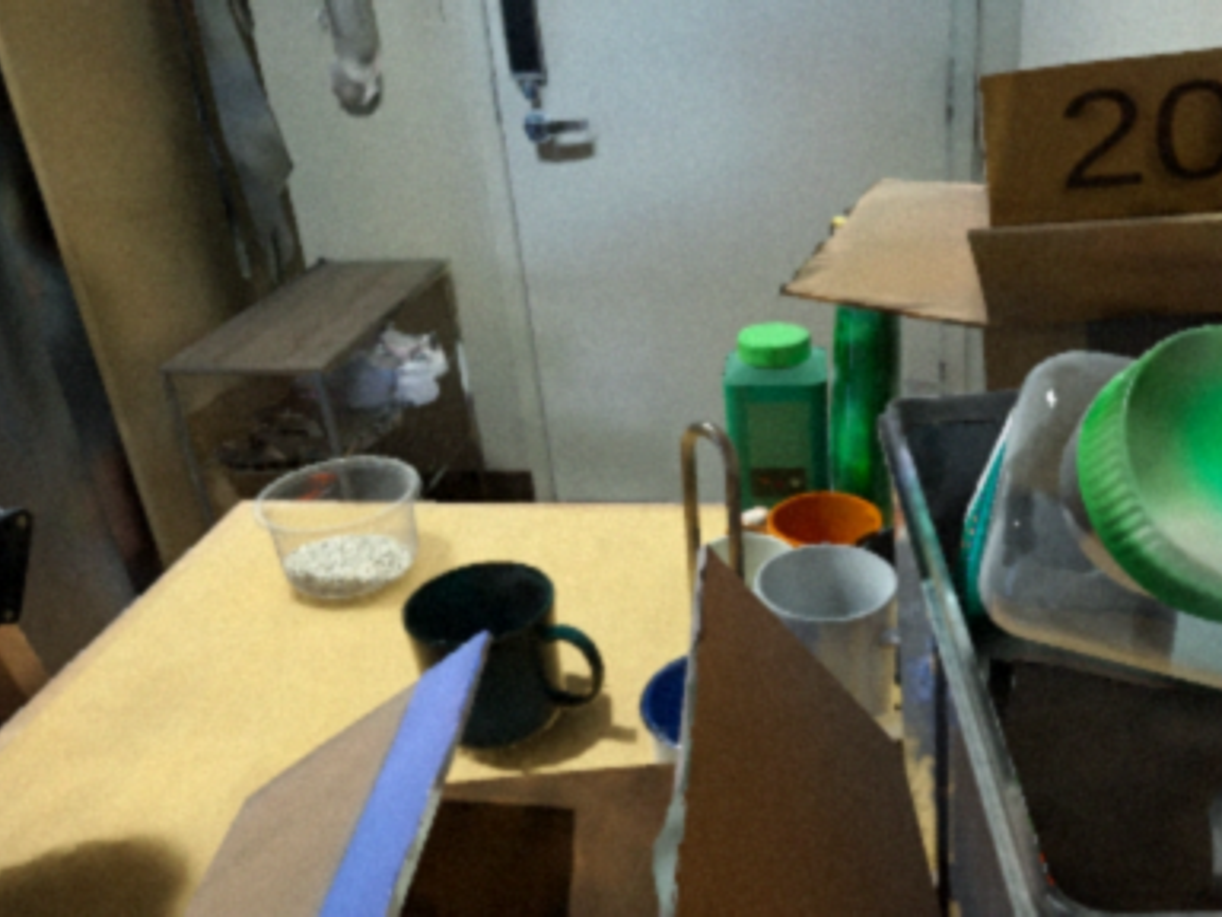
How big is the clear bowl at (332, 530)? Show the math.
Real size: about 12.7 cm
Opposite edges: (257, 526), (416, 526)
Size in pixels = 416 - 257 = 159 px
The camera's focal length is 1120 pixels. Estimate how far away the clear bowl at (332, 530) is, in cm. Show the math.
Depth = focal length * real size / size in pixels = 1120 * 12.7 / 159 = 89.5 cm
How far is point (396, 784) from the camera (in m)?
0.284
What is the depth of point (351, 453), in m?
2.013
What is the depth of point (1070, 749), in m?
0.276
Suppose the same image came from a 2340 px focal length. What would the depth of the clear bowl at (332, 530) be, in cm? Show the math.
Depth = focal length * real size / size in pixels = 2340 * 12.7 / 159 = 186.9 cm
